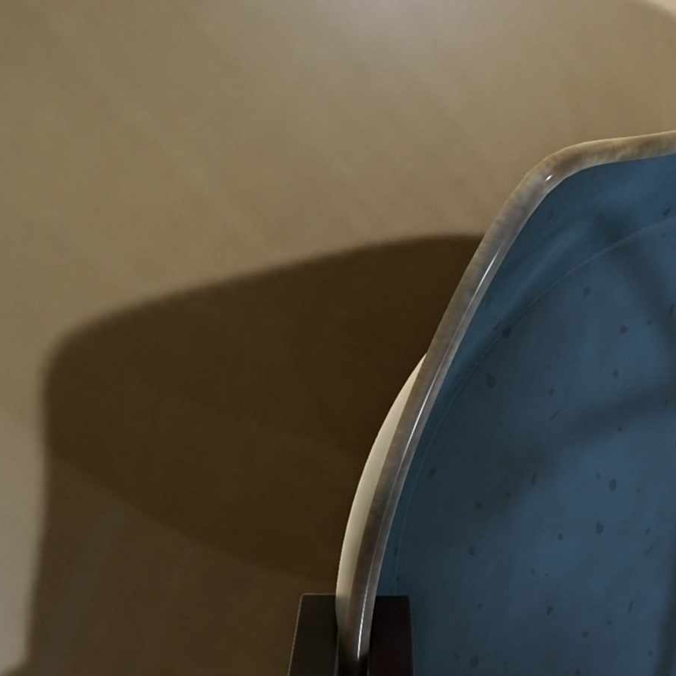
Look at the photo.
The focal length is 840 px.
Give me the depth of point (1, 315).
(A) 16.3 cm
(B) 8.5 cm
(A)
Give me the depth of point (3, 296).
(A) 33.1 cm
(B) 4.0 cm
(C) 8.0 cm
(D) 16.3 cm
(D)
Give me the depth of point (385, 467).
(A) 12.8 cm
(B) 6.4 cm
(A)
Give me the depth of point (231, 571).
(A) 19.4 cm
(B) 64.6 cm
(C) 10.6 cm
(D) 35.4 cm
(A)
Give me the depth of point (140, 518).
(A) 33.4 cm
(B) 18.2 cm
(B)
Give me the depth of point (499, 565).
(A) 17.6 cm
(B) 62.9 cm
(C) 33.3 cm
(A)
